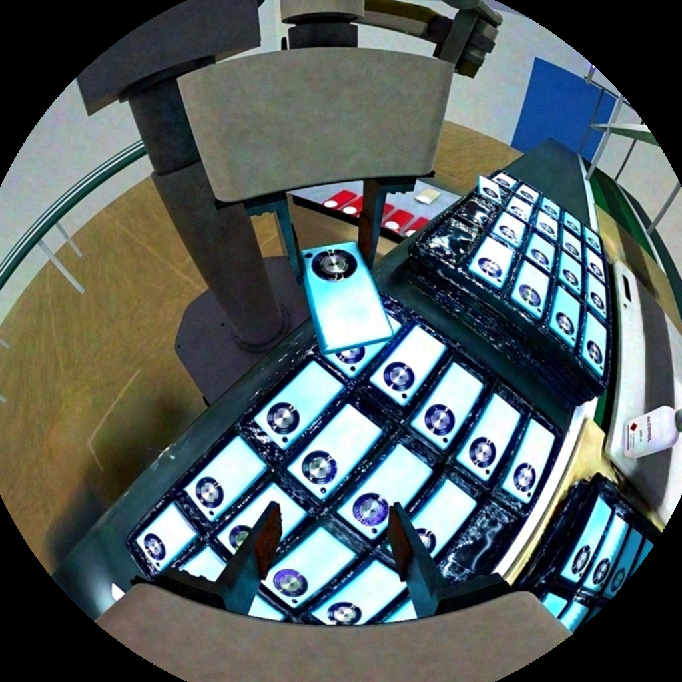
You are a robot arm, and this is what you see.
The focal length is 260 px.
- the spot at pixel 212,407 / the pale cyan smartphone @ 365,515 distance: 0.231 meters
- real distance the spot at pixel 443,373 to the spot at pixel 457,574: 0.262 meters
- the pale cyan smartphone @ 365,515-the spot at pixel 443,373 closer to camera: the pale cyan smartphone @ 365,515
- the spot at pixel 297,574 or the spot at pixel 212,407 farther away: the spot at pixel 212,407
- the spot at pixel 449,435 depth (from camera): 0.271 meters
